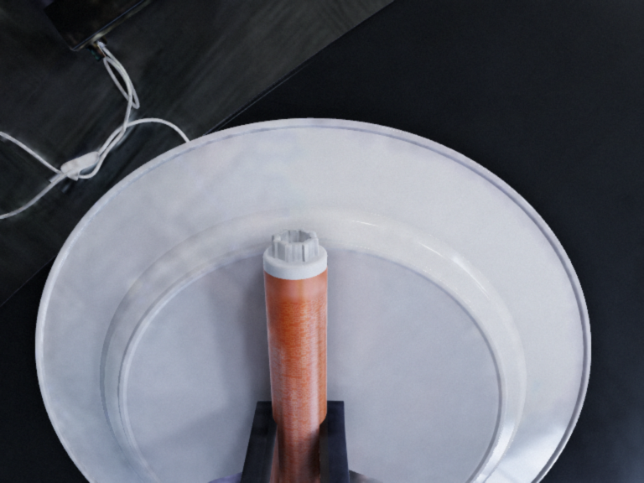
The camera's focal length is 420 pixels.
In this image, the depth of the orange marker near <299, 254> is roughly 10 centimeters.
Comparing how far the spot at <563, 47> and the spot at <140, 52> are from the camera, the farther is the spot at <140, 52>.
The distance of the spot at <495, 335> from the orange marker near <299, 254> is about 7 centimeters.
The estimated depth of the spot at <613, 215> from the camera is 13 centimeters.
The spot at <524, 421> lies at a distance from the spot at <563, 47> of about 12 centimeters.
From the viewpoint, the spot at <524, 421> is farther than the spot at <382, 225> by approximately 3 centimeters.
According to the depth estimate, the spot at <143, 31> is 75 centimeters from the camera.
